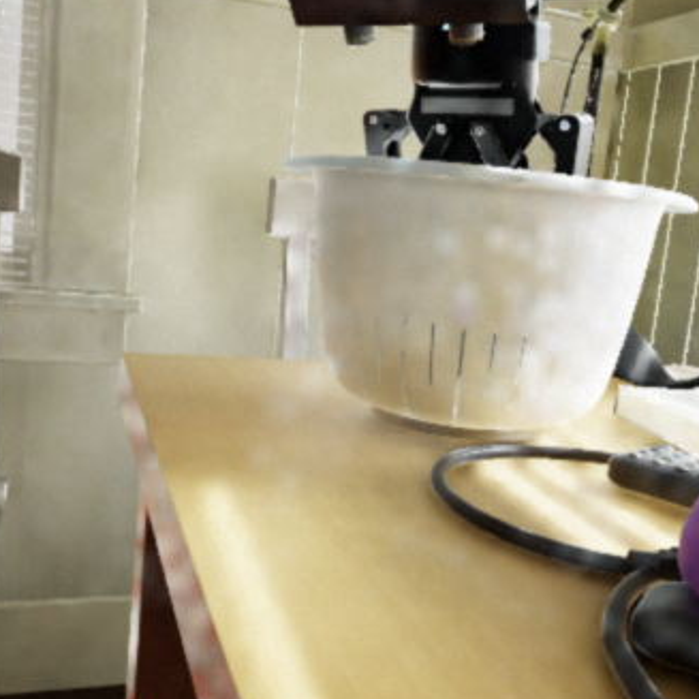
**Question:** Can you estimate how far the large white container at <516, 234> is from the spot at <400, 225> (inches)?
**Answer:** 2.5 in

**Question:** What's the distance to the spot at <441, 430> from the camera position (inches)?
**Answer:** 21.4 in

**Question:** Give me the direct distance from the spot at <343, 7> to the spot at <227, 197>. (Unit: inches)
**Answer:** 42.9 in

